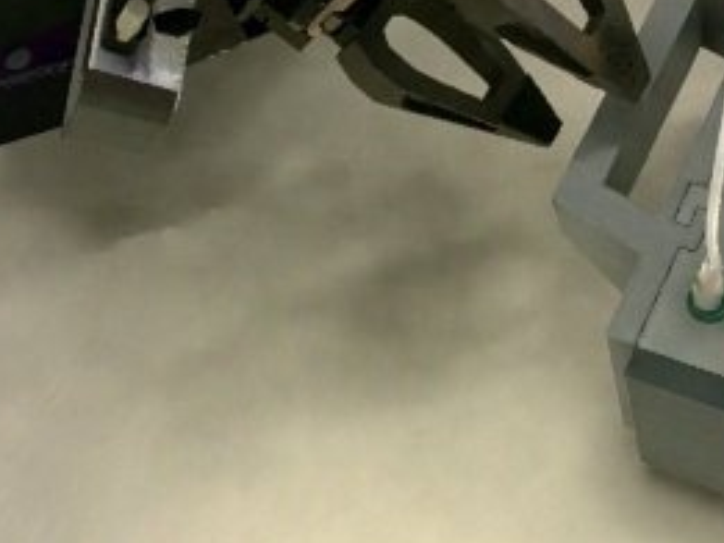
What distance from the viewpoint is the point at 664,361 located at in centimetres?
28.5

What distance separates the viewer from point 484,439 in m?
0.382

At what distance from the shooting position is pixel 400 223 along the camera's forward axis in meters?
0.447

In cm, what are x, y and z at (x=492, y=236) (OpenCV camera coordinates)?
(5.7, -1.5, 42.8)

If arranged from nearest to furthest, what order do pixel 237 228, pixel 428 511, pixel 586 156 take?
pixel 586 156, pixel 428 511, pixel 237 228

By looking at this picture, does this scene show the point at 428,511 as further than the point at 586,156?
Yes

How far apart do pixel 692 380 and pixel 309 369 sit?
7.29 inches

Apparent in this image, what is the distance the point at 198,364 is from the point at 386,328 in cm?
8.4

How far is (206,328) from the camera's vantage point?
1.470 feet

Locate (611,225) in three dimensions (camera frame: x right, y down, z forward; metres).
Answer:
(0.081, -0.015, 0.314)

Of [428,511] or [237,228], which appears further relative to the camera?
[237,228]

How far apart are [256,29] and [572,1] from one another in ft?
0.917

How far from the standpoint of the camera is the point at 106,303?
1.547 feet

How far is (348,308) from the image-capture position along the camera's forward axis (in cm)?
43.1

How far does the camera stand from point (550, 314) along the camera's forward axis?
0.401m

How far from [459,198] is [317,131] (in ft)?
0.284

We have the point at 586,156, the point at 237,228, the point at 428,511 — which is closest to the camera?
the point at 586,156

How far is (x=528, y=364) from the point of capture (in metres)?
0.392

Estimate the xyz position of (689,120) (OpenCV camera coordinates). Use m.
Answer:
(0.147, -0.068, 0.429)

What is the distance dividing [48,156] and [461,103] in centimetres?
26.5

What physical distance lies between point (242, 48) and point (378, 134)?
0.344ft

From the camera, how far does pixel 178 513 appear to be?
40.5cm
